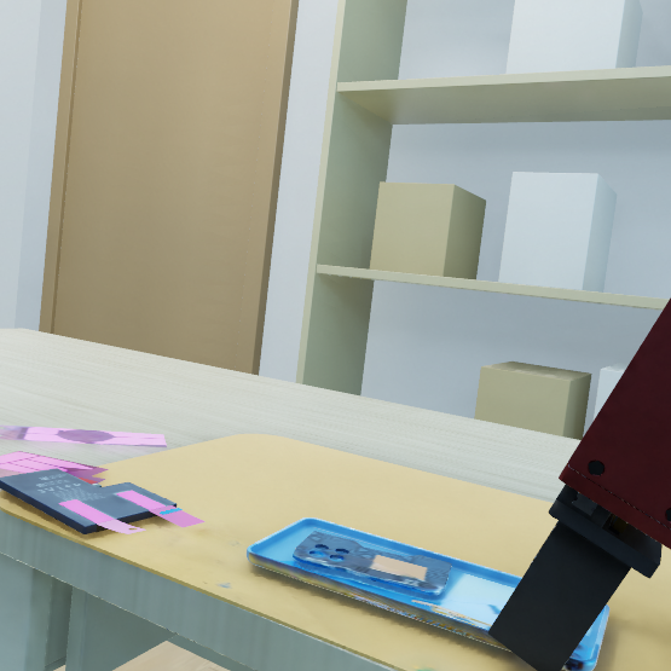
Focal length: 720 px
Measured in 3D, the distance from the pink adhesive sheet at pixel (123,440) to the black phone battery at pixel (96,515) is 7.6 inches.
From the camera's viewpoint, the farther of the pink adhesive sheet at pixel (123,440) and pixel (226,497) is the pink adhesive sheet at pixel (123,440).
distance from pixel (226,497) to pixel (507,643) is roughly 8.7 inches
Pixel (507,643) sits 11.5 inches from the camera.
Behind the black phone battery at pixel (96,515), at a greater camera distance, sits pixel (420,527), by 2.9 inches.
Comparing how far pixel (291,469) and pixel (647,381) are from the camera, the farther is pixel (291,469).
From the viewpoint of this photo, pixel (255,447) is 23.8 inches away.
